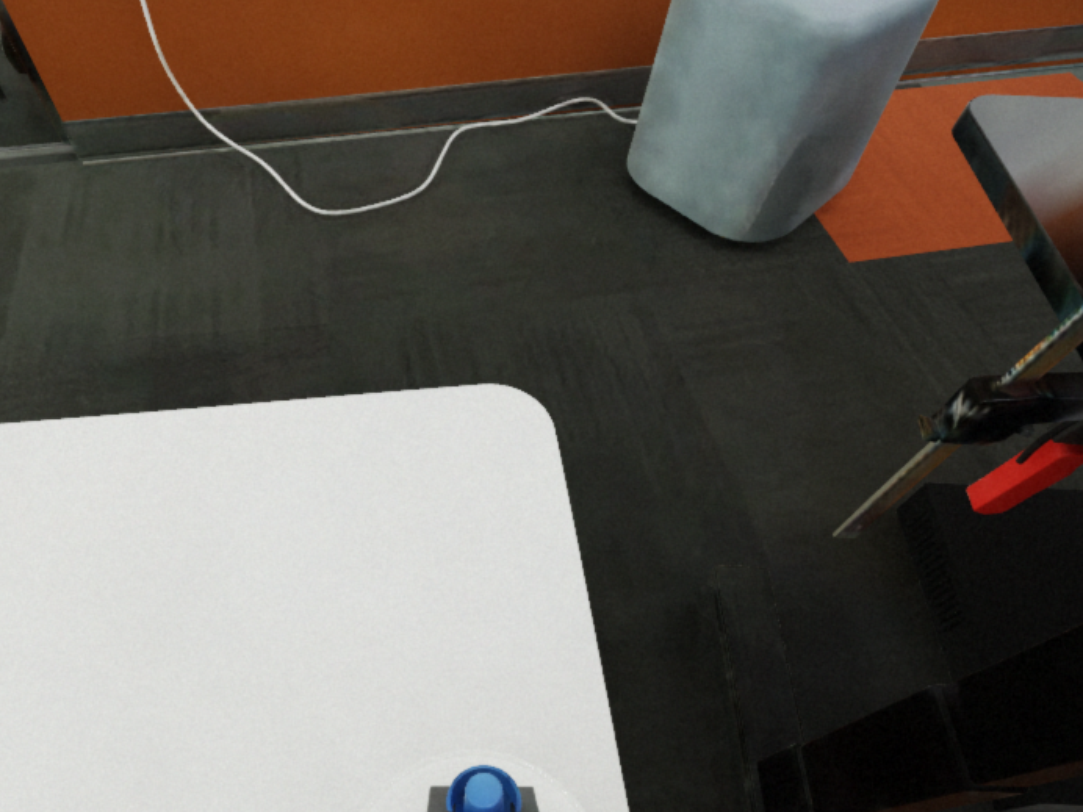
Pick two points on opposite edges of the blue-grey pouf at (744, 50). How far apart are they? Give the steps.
Actual size: about 46.6 cm
Edge pixels: (668, 13), (879, 118)
Size in the image = sqrt((879 - 668)^2 + (118 - 13)^2) = 236 px
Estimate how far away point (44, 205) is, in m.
1.49
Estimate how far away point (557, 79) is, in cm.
163.6
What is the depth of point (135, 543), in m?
0.38
